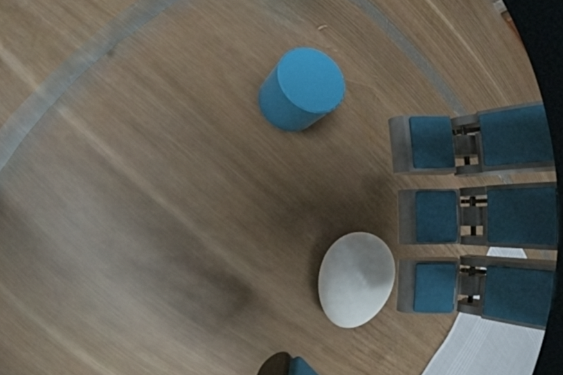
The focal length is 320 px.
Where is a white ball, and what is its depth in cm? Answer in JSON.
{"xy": [348, 275], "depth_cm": 17.5}
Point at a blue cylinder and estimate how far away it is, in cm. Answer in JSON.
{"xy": [319, 79], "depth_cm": 17.0}
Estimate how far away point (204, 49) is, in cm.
18.5
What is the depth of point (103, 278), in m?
0.163
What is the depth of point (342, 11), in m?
0.225
